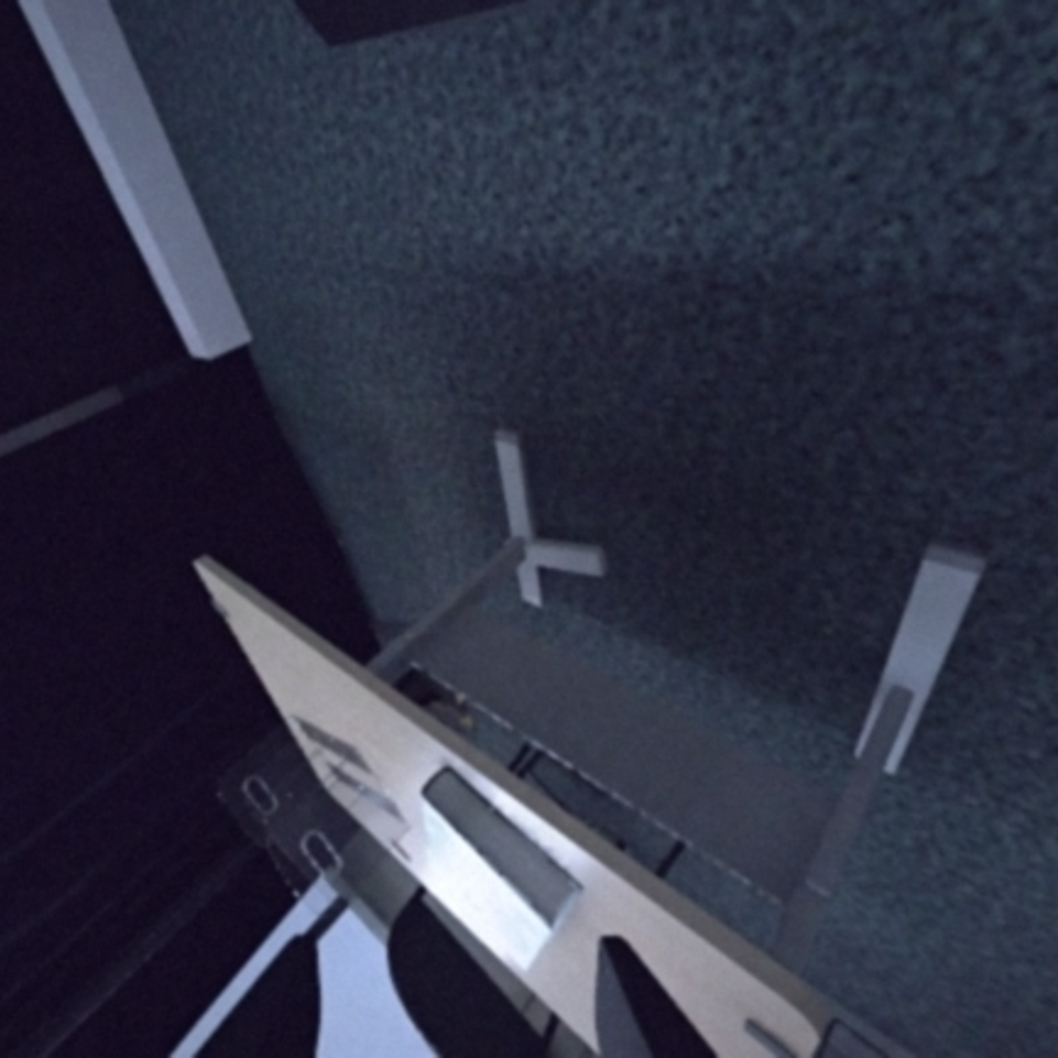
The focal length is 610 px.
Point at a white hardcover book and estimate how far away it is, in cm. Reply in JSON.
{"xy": [468, 821], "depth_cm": 51.7}
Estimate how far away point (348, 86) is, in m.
1.022
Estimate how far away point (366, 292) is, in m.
1.293
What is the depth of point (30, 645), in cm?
160.6
